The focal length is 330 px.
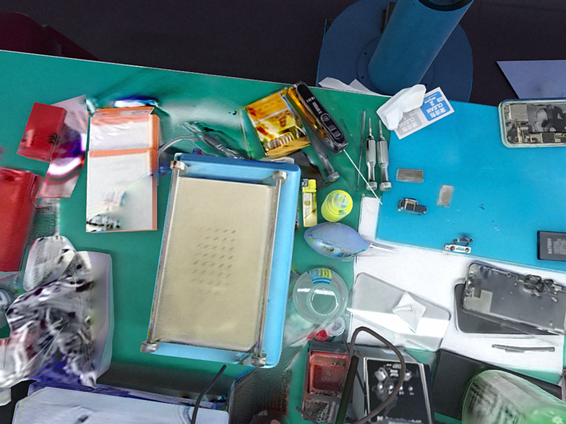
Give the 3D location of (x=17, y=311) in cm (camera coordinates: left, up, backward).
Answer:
(33.9, -12.7, -42.2)

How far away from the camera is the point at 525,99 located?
1.615ft

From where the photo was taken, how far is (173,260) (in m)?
0.385

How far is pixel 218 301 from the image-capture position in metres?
0.376

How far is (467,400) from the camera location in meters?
0.430

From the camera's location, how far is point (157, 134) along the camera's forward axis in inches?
20.09

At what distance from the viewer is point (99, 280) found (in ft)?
1.490

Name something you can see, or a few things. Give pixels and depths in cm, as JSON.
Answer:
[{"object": "white paper sheet", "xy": [404, 272], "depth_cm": 47.8}, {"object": "translucent rounded rectangle", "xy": [363, 303], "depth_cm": 47.4}, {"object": "black screen", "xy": [475, 324], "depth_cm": 46.2}, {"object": "heating machine", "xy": [236, 206], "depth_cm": 39.1}]

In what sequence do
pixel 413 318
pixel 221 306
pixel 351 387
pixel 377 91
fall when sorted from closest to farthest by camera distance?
pixel 351 387 < pixel 221 306 < pixel 413 318 < pixel 377 91

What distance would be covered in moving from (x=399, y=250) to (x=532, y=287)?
0.185 m

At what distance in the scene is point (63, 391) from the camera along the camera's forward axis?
0.378 meters

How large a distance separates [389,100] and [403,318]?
0.323 m

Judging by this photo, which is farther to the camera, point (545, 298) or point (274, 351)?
point (545, 298)

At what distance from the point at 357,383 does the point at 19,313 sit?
1.435 ft

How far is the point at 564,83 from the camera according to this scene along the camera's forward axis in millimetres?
1356

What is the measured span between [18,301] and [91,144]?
0.236 meters

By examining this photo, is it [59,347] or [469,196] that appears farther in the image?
[469,196]

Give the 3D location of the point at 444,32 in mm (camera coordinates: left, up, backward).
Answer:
(-396, 439, -808)
